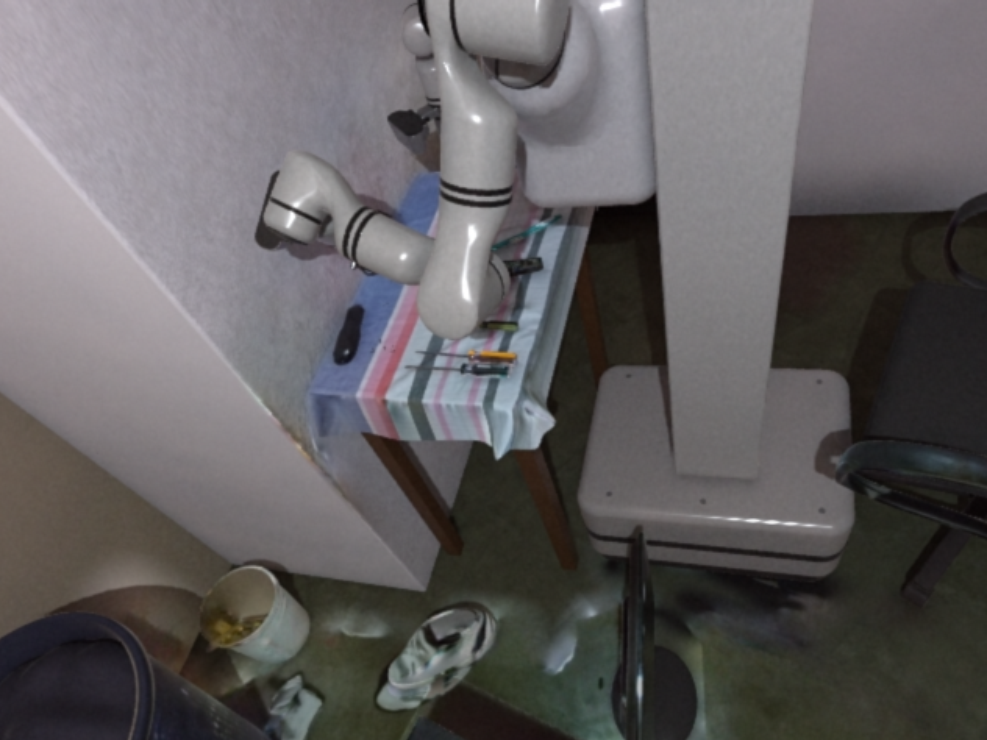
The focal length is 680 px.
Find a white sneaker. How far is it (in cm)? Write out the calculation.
Position in the image: (425, 653)
Endpoints: (388, 672), (496, 618)
Size in the image = √((496 − 388)² + (672 − 618)²) = 121 px
Physical size ≈ 26.1 cm
Distance from the camera = focal length × physical size ÷ size in the image = 680 × 26.1 ÷ 121 = 146.7 cm
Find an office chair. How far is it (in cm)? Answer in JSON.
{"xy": [953, 372], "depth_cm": 118.7}
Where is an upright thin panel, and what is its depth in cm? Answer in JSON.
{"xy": [661, 704], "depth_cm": 137.6}
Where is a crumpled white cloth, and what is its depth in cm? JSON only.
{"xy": [288, 723], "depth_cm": 151.5}
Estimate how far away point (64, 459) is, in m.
1.353
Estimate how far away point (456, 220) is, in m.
0.640
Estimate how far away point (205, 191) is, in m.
0.911
